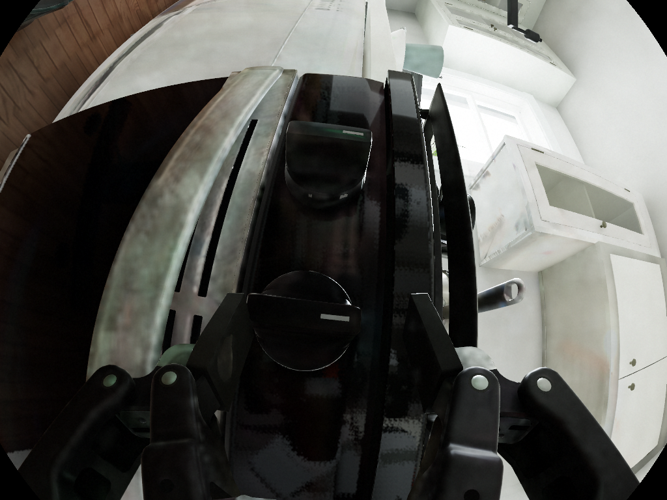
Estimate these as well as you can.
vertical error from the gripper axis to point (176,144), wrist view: 2.6 inches up
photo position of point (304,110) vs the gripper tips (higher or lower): higher
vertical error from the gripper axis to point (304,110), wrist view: 3.4 inches up
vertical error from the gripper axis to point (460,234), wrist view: 0.2 inches up
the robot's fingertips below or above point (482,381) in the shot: above
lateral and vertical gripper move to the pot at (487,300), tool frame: 7.5 inches to the right; 4.3 inches down
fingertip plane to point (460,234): 2.8 inches
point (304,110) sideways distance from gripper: 0.8 inches to the left
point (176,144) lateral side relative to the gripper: left
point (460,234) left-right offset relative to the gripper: 3.5 inches to the right
